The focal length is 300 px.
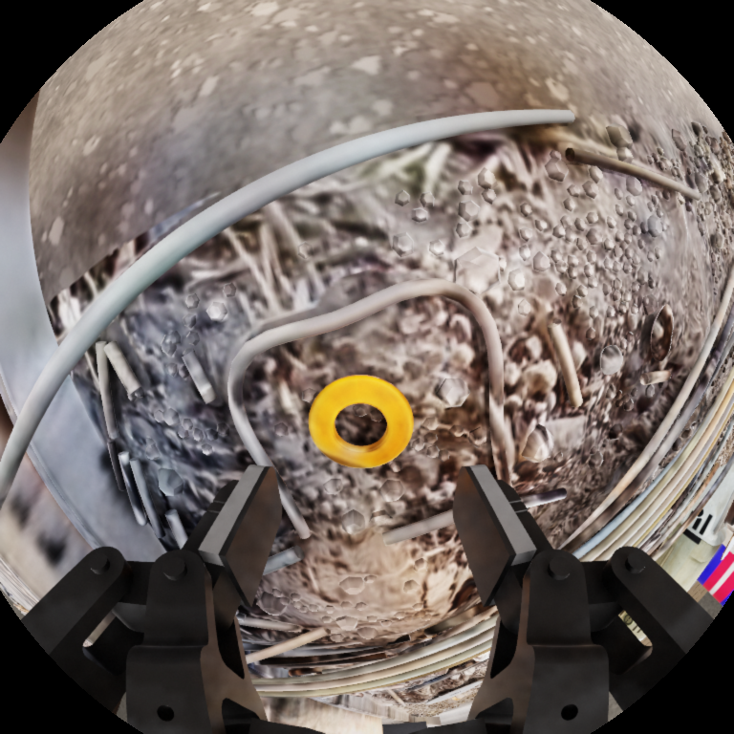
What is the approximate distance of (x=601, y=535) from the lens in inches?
5.78

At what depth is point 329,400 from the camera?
10.8cm

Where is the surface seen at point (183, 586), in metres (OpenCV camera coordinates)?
(-0.033, 0.039, 0.036)

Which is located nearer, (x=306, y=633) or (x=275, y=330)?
(x=275, y=330)

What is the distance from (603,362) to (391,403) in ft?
0.343

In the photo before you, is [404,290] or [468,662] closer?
[404,290]

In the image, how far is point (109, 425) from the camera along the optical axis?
10.8 cm

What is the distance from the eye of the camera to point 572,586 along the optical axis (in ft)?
0.112

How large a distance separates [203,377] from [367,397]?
67 millimetres

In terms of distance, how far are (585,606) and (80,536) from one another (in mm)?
199

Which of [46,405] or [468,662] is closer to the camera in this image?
[46,405]

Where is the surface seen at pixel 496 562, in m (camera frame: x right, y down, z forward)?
(0.028, 0.043, 0.051)

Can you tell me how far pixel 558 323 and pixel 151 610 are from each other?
15.0cm

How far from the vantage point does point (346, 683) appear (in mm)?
97

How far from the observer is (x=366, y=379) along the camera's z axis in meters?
0.105

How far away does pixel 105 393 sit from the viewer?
0.341 feet

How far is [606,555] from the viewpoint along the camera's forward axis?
0.306 feet
